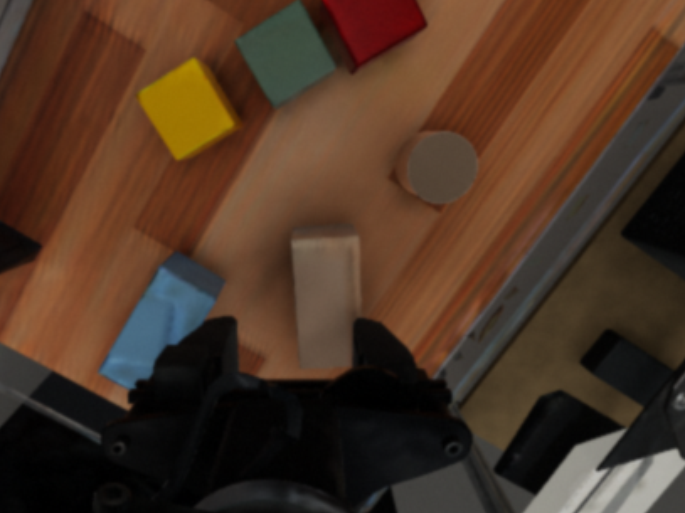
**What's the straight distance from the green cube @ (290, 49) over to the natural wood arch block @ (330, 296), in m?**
About 0.102 meters, straight-line.

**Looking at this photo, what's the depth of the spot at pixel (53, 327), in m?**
About 0.244 meters.

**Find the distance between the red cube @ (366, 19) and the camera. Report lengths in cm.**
The depth is 19.3 centimeters.

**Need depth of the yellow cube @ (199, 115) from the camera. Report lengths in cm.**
Its depth is about 19.7 centimeters.

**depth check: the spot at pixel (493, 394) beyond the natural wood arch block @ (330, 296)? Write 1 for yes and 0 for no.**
1

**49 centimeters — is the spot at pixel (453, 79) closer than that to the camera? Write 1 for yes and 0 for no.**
1

